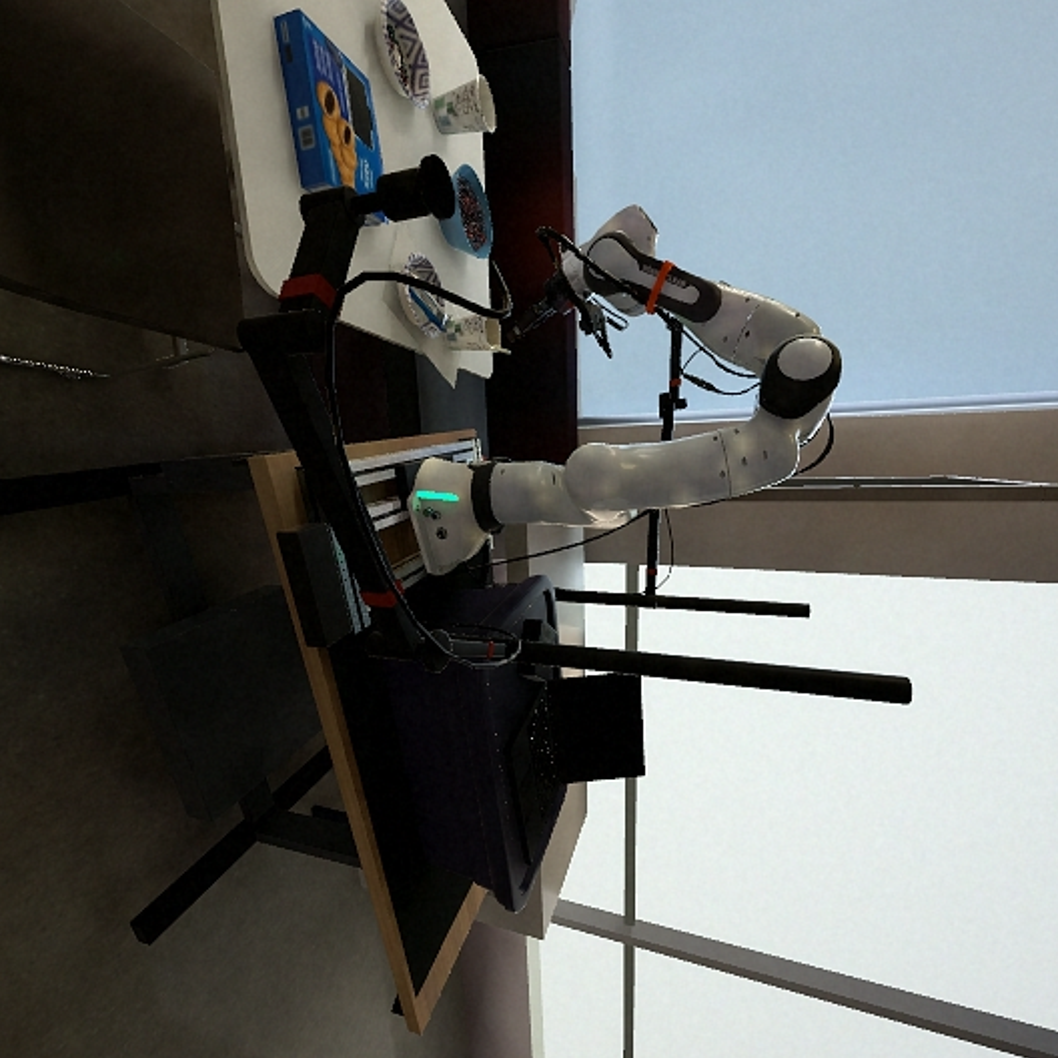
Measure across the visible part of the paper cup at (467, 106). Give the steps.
True size ~ 13.5 cm
Opposite edges: (432, 112), (492, 102)
Apparent size = sqrt((492 - 432)**2 + (112 - 102)**2) = 61 px
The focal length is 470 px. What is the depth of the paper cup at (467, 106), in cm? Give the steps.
Depth = focal length * true size / apparent size = 470 * 13.5 / 61 = 104.0 cm
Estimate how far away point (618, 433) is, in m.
1.951
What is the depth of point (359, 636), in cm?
75.8
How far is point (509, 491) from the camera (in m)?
0.799
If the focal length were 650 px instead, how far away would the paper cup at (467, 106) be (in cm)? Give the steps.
Depth = focal length * true size / apparent size = 650 * 13.5 / 61 = 143.9 cm
